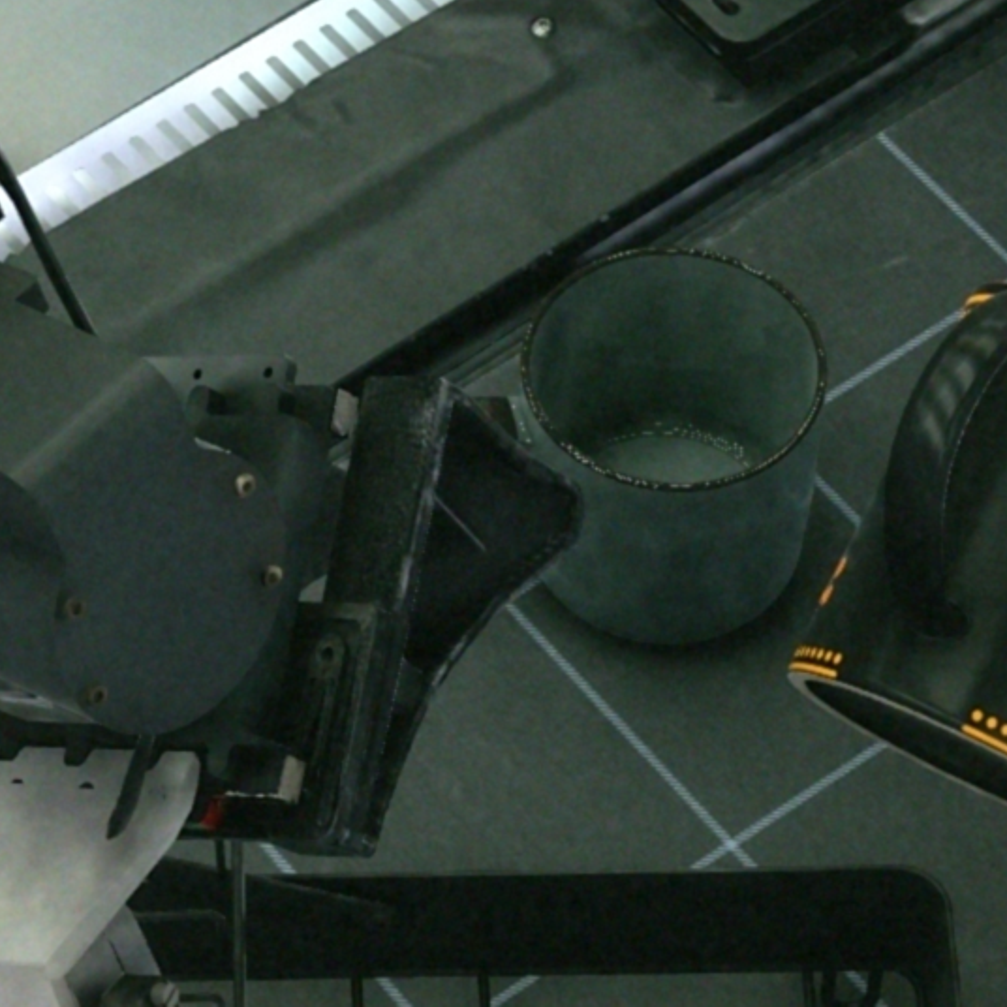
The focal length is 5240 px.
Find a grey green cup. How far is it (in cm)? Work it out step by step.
Pixel: (649, 344)
Edge pixels: (604, 257), (745, 622)
Size in the image = √((745 - 604)² + (622 - 257)²) = 391 px
Physical size ≈ 11.7 cm
Depth = focal length · physical size / size in the image = 5240 · 11.7 / 391 = 156.8 cm
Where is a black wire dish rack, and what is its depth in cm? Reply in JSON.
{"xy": [446, 915], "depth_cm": 145.8}
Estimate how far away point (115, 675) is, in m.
0.967
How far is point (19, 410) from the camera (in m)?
0.958
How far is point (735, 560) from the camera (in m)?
1.537
